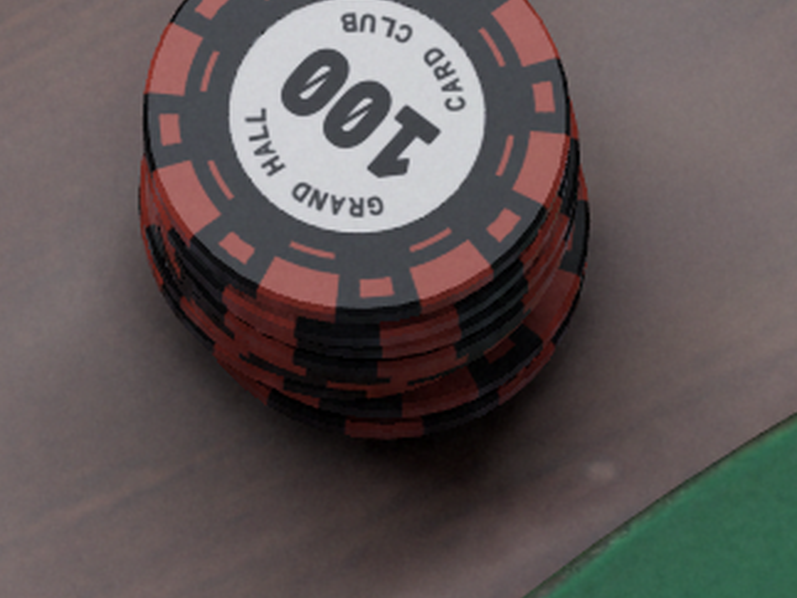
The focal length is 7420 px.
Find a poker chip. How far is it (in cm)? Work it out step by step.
Pixel: (415, 174)
Endpoints: (143, 122), (569, 122)
Size in the image = 569 - 143 = 426 px
Actual size: about 4.0 cm
Depth = focal length * actual size / size in the image = 7420 * 4.0 / 426 = 69.7 cm
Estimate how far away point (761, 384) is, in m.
0.715
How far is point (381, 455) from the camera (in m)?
0.713
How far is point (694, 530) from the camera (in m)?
0.706
